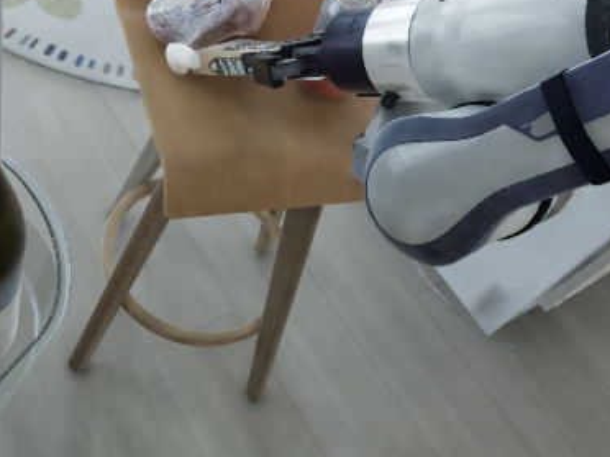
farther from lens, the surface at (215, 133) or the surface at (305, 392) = surface at (305, 392)
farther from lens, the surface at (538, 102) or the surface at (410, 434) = surface at (410, 434)
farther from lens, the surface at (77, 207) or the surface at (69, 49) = surface at (69, 49)
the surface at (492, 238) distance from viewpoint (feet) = 1.5
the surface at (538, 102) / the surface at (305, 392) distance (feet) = 3.1
